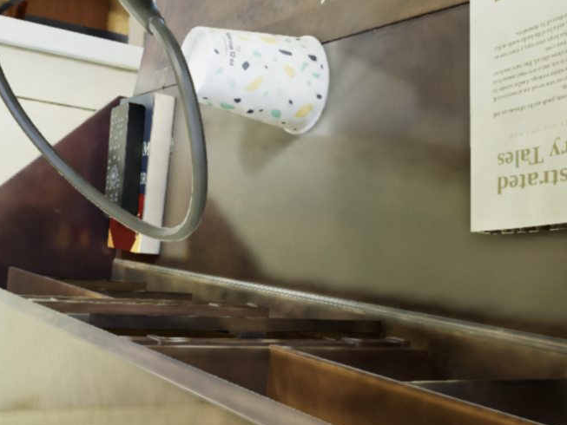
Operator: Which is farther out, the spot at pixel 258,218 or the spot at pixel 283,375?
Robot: I'd go with the spot at pixel 258,218.
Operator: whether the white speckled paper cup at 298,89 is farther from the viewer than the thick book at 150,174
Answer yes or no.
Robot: No
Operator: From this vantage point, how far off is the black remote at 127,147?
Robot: Maybe 0.908m.
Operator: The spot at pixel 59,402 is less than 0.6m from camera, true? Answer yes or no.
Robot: Yes
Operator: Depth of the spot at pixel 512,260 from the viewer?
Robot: Estimated at 0.481m.
